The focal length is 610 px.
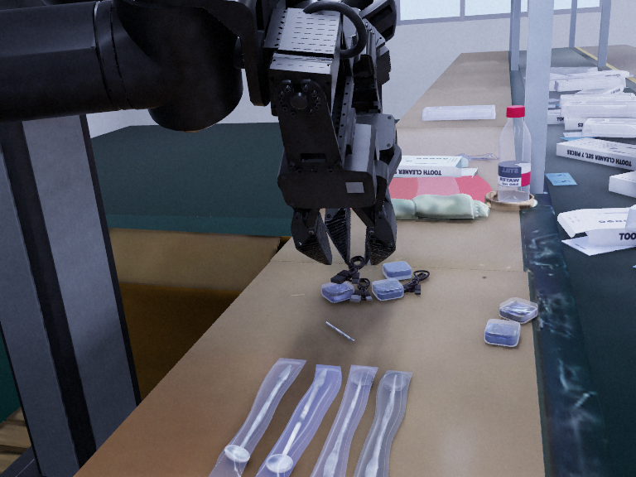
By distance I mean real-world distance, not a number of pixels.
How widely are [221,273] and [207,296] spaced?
0.182 ft

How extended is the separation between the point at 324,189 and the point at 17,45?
9.61 inches

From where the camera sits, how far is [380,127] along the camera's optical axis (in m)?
0.700

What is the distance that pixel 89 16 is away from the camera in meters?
0.402

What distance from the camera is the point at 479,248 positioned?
93.6 centimetres

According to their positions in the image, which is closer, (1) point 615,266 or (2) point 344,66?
(2) point 344,66

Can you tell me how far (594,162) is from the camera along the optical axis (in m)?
1.390

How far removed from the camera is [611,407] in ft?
1.832

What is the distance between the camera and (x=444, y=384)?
60.1cm

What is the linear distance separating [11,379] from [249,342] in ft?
5.954

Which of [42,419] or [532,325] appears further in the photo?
[42,419]

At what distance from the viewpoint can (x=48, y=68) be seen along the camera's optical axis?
0.398m

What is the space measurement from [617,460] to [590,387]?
0.308 feet

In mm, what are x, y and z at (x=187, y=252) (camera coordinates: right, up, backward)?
(-289, -30, -1359)

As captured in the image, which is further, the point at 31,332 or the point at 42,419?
the point at 42,419

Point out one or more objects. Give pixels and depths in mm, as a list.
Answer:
- green folded cloth (416,208): 1093 mm
- wrapped dental mirror (389,387): 583 mm
- black cable (342,279): 637 mm

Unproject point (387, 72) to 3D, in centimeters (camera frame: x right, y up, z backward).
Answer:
(8.8, 21.0, -77.4)
